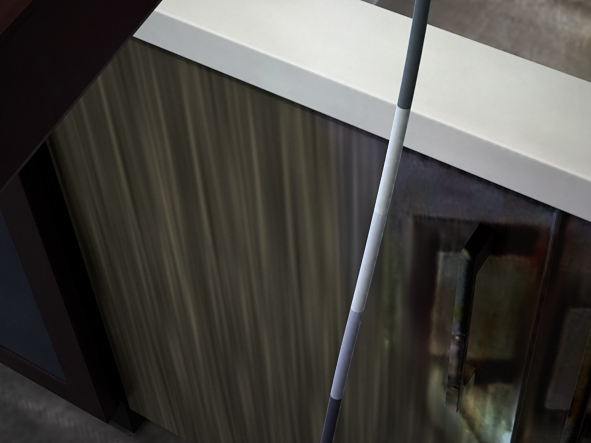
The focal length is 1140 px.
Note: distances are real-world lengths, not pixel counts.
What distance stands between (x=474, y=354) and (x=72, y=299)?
0.543 m

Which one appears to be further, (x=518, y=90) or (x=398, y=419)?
(x=398, y=419)

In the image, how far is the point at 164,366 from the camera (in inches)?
54.06

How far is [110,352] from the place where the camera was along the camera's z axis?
1.452m

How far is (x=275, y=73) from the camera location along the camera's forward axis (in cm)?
84.4

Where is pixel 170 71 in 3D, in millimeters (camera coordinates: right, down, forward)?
(-102, -122, 934)

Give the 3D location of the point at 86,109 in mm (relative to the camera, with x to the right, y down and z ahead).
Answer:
(-193, -103, 1052)

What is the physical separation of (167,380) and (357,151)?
618 millimetres

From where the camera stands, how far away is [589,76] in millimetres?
1043

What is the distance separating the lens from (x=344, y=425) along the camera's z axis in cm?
121.4

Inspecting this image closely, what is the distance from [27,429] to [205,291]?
0.588m

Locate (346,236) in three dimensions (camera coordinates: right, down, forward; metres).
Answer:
(0.042, 0.012, 0.960)

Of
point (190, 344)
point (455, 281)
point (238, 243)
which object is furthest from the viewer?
point (190, 344)

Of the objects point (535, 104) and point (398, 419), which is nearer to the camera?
point (535, 104)

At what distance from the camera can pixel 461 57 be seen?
82.0 cm

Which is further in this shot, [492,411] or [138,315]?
[138,315]

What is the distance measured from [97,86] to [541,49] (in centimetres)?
41.1

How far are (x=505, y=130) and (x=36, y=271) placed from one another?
692mm

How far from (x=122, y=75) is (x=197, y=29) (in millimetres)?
142

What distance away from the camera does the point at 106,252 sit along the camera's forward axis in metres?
1.241

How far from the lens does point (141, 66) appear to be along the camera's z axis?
952 mm

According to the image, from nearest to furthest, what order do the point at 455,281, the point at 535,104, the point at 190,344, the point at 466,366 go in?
the point at 535,104 → the point at 455,281 → the point at 466,366 → the point at 190,344

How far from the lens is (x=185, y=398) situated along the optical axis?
140.6 centimetres
